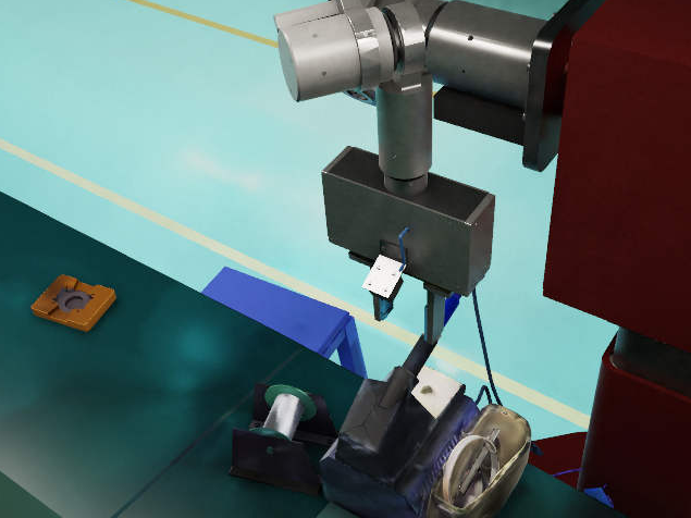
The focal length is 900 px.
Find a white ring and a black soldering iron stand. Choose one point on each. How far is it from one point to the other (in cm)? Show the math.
White ring: pixel (463, 442), depth ≈ 93.2 cm
Black soldering iron stand: pixel (387, 409), depth ≈ 89.6 cm
Offset across the image ≈ 9.0 cm
Depth offset = 93.2 - 89.6 = 3.6 cm
Total distance = sqrt(offset across the image^2 + depth offset^2) = sqrt(9.0^2 + 3.6^2) = 9.7 cm
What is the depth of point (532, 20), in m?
0.824
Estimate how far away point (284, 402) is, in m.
1.024
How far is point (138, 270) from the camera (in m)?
1.322
